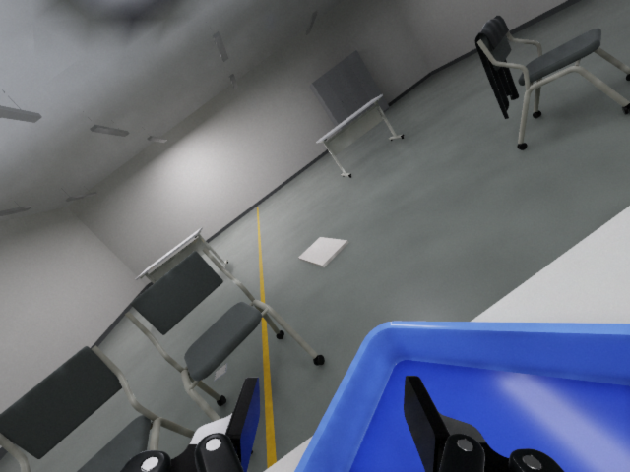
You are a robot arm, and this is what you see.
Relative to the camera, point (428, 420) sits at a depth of 12 cm.
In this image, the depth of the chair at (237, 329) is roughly 162 cm.
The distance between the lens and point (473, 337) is 33 cm.
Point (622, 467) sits 22 cm from the camera.
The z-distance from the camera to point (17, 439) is 138 cm.
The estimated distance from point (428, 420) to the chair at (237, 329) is 162 cm.
